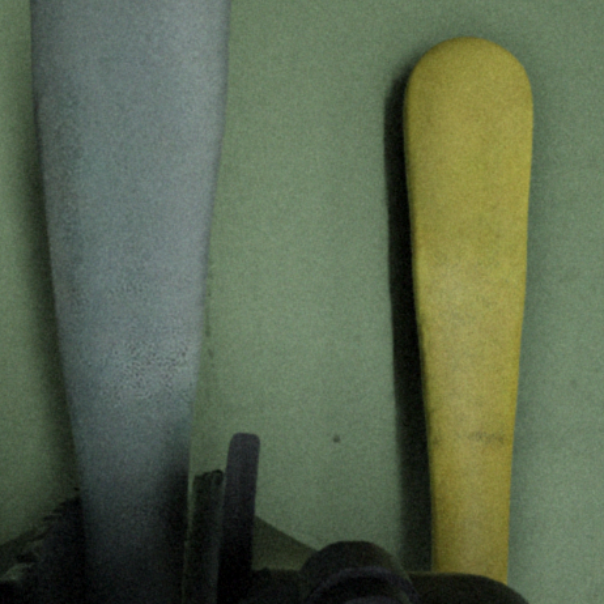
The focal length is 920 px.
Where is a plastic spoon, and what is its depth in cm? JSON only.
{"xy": [120, 102], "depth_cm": 10.3}
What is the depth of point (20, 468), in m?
0.174
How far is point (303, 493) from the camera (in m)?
0.169
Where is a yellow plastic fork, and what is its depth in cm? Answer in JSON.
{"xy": [462, 139], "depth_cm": 16.3}
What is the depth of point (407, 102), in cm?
16.7
